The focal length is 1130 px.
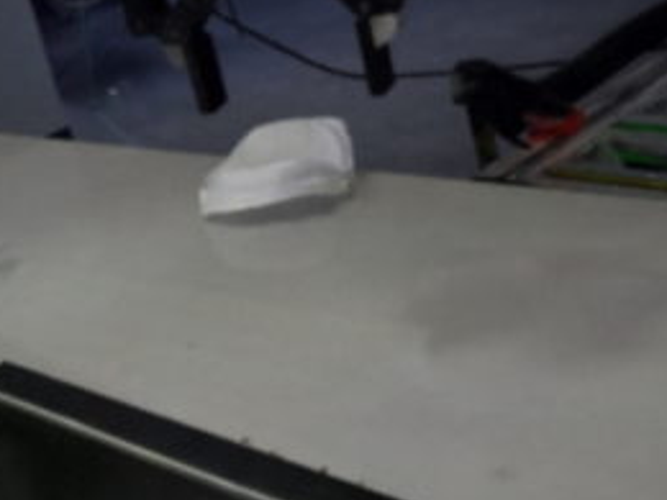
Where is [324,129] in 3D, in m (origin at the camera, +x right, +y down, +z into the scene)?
(-0.005, -0.059, 0.553)

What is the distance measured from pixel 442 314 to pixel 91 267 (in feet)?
0.601

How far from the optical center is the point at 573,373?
1.165 feet

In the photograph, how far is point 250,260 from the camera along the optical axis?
1.586 ft

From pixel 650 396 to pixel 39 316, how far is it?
0.842 ft

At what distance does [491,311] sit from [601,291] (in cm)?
3.9

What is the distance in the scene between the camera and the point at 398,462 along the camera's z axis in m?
0.329

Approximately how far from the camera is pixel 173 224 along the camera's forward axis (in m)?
0.541

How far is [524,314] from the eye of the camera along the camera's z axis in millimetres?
395

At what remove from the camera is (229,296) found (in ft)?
1.491

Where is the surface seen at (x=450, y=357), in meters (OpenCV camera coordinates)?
(0.039, 0.036, 0.378)

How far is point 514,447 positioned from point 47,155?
44.8 cm

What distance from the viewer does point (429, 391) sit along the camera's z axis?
1.185ft

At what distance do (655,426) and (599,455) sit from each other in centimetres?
2.0

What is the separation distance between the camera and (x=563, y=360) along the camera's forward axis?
0.363 meters

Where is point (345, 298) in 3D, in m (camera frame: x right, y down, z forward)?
(0.004, 0.019, 0.432)

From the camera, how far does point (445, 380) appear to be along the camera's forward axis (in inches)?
14.37
